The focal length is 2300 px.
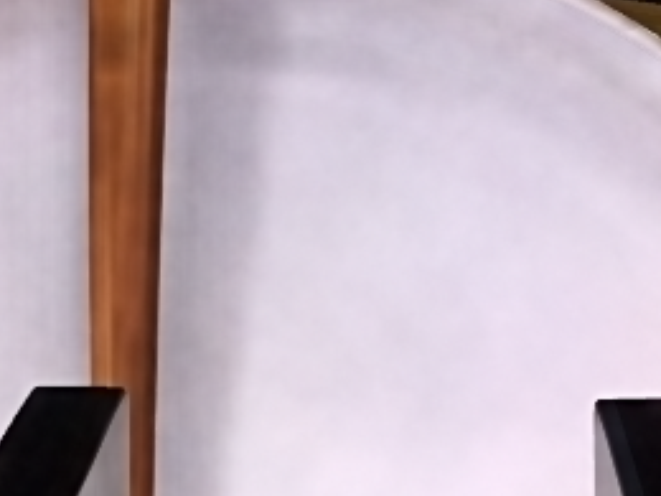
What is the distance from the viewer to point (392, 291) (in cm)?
33.8

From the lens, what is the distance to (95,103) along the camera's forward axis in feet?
1.015

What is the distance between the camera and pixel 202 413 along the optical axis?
1.100 ft

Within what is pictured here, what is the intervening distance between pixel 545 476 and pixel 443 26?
6.9cm

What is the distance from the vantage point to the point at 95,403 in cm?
16.3

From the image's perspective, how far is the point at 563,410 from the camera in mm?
342

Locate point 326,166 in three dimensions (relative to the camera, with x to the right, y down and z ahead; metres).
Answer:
(-0.001, -0.012, 0.335)

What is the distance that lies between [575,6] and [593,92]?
20 millimetres

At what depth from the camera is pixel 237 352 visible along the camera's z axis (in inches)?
13.21

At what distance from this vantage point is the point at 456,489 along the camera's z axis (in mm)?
340

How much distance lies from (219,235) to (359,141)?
0.025 metres

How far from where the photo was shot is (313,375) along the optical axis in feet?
1.106

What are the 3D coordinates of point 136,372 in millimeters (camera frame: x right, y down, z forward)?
(-27, 17, 316)

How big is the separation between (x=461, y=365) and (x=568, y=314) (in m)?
0.018

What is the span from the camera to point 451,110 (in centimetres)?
33.7

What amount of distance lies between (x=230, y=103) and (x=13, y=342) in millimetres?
46

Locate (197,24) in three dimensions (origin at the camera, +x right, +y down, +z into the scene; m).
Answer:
(-0.019, -0.032, 0.332)

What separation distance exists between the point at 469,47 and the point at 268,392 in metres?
0.058
